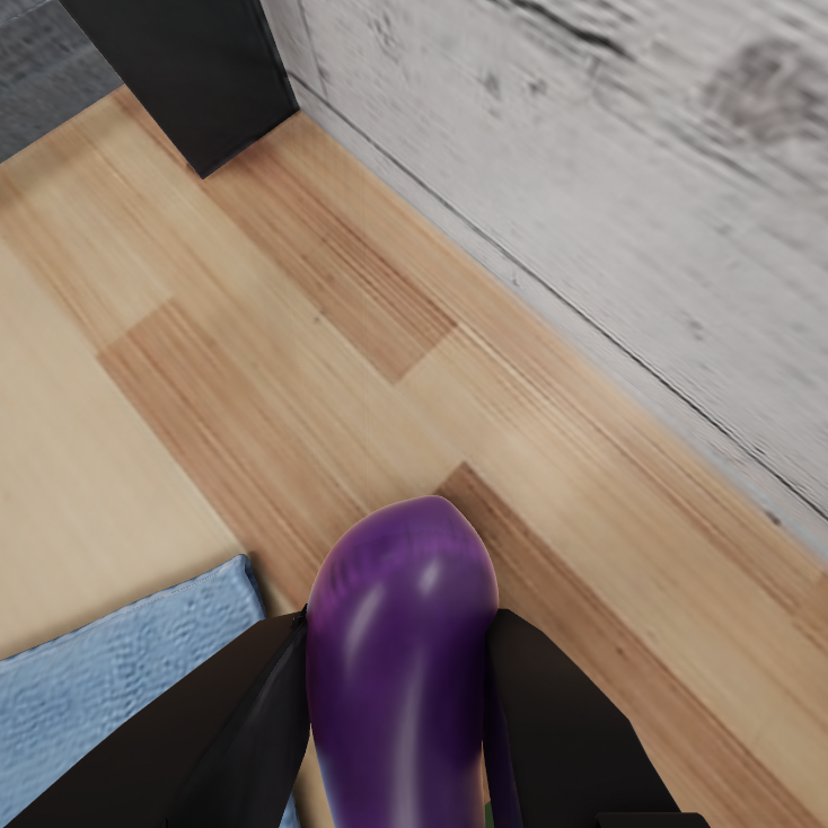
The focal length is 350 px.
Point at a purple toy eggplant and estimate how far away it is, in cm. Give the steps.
Pixel: (394, 581)
Edges: (311, 724), (482, 718)
Span in pixels = √((482 − 311)² + (724 − 718)²) = 171 px
True span ≈ 3.0 cm
Depth = focal length × true span ÷ span in pixels = 350 × 3.0 ÷ 171 = 6.1 cm
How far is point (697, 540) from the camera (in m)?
0.097
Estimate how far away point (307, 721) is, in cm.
6.4
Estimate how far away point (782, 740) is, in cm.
8.6
